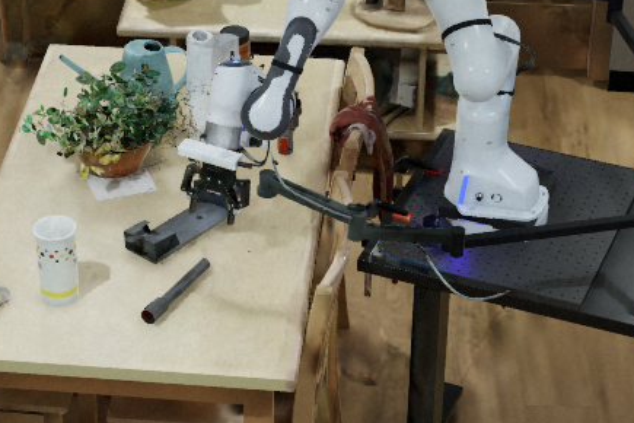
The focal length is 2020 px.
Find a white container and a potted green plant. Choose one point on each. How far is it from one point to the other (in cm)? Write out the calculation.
White container: at (57, 250), depth ~ 414.0 cm
Potted green plant: at (91, 133), depth ~ 452.8 cm
Difference across the image ~ 26.7 cm
Depth difference = 452.8 - 414.0 = 38.8 cm
Distance = sqrt(difference across the image**2 + depth difference**2) = sqrt(26.7**2 + 38.8**2) = 47.1 cm
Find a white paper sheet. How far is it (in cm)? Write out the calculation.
Pixel: (105, 193)
Edges: (90, 188), (151, 177)
Apparent size = sqrt((151 - 90)**2 + (188 - 177)**2) = 62 px
True size ~ 14.4 cm
Depth = focal length * true size / apparent size = 2020 * 14.4 / 62 = 469.2 cm
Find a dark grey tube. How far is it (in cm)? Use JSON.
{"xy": [161, 304], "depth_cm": 417.7}
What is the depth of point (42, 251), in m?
4.150
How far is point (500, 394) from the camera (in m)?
5.145
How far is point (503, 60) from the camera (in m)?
4.127
